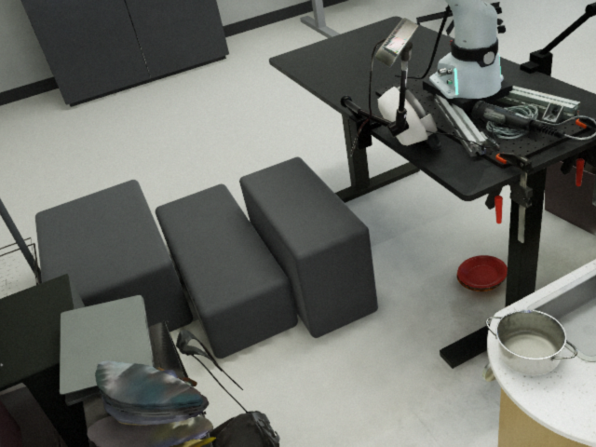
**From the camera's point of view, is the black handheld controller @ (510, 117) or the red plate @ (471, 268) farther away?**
The red plate.

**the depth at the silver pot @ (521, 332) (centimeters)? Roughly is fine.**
124 centimetres.

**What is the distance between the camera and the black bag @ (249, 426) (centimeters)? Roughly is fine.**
134 centimetres.

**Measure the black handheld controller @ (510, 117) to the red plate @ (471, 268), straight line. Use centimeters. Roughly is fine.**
78 centimetres.

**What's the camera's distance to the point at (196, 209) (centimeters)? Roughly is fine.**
244 centimetres.

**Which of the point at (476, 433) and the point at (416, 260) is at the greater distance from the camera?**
The point at (416, 260).

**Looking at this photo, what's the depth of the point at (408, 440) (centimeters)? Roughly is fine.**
172 centimetres.

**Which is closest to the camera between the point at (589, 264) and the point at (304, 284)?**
The point at (589, 264).

